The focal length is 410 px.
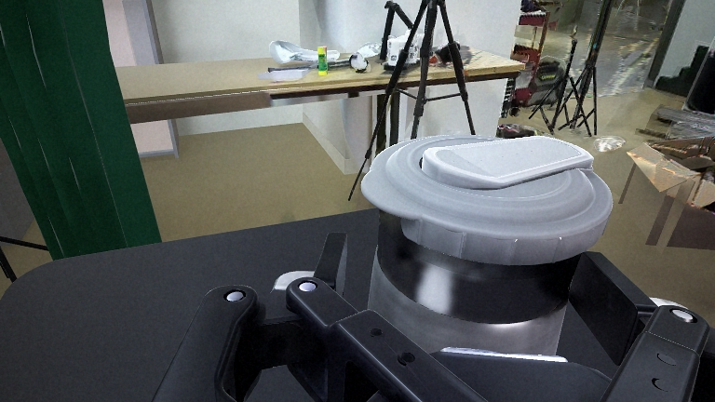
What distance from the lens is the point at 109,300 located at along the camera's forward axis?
453mm

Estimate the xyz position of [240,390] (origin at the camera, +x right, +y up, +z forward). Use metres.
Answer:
(-0.030, -0.049, 0.107)

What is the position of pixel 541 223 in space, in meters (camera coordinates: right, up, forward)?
(0.055, -0.007, 0.124)

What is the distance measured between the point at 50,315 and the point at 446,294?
0.463 meters

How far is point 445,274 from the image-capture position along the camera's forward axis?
0.448 ft

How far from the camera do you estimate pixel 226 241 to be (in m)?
0.553

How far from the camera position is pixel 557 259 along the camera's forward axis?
0.409ft

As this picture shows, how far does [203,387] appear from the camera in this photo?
0.079m

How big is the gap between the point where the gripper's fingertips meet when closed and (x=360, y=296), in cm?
30.9

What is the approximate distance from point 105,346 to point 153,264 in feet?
0.414

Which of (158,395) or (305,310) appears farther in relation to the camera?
(305,310)

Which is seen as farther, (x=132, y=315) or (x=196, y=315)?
(x=132, y=315)

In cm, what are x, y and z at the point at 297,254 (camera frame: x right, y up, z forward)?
(-7.7, -6.9, 53.1)

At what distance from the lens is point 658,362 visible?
0.086 meters

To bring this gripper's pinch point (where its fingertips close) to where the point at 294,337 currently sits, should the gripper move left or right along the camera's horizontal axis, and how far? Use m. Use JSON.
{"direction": "left", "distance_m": 0.056}

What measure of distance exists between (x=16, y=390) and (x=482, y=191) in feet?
1.420

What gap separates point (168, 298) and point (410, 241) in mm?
400

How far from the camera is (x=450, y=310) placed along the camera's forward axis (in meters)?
0.143

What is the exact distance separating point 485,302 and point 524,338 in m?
0.023

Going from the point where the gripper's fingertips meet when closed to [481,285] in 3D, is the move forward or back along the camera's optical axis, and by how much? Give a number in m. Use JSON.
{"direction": "back", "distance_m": 0.037}

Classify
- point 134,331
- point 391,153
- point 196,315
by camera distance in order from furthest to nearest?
1. point 134,331
2. point 391,153
3. point 196,315

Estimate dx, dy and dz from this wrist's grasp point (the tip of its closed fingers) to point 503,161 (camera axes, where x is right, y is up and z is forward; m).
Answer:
(0.015, 0.034, -0.018)

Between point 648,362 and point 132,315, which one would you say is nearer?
point 648,362

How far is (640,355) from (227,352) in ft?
0.288

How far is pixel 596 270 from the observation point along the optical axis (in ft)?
0.455

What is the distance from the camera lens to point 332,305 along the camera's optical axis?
0.348 feet

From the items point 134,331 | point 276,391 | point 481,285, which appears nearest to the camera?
point 481,285
